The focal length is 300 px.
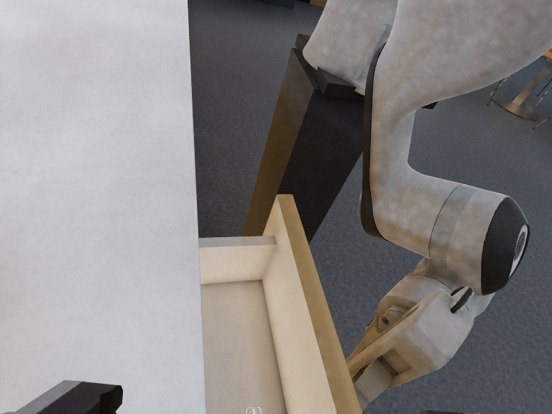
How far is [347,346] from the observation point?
1083 mm

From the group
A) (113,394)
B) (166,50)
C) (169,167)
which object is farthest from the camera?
(166,50)

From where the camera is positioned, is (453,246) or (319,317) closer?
(319,317)

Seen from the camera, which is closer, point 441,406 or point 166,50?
point 166,50

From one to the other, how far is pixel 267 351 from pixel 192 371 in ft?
0.60

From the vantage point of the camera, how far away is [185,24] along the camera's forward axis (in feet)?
1.55

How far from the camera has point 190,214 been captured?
23.4 cm

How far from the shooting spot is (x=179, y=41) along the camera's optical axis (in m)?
0.43

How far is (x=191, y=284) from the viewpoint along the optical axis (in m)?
0.20

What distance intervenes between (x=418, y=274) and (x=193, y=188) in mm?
279

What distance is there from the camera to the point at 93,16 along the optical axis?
41.3 cm

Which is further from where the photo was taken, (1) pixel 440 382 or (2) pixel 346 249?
(2) pixel 346 249

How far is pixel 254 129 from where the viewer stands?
1827mm

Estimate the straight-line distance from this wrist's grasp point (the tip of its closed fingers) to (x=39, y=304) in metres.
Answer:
0.16

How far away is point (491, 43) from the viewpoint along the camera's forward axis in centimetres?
17.8

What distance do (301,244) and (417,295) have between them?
0.14 meters

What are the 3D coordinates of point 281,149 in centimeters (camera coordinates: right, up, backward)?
(1.0, 11.2, -57.6)

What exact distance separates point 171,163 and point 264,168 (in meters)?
0.43

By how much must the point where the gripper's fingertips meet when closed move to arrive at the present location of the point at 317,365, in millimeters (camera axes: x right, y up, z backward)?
(35, -67, -153)

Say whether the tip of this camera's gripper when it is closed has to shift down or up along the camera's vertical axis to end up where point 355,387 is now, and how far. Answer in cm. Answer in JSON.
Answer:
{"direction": "down", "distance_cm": 10.7}

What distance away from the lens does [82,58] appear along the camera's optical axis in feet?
1.11

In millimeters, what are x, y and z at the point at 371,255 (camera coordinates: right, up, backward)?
(447, -228, -1393)

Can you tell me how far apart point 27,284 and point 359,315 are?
1175 mm

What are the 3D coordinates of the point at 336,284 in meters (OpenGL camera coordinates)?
(0.252, -0.324, -1.243)

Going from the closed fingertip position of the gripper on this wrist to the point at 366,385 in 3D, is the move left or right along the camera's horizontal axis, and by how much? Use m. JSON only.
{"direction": "right", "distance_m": 0.085}

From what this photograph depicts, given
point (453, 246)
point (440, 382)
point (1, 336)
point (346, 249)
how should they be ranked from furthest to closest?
point (346, 249)
point (440, 382)
point (453, 246)
point (1, 336)

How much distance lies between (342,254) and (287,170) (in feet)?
2.93
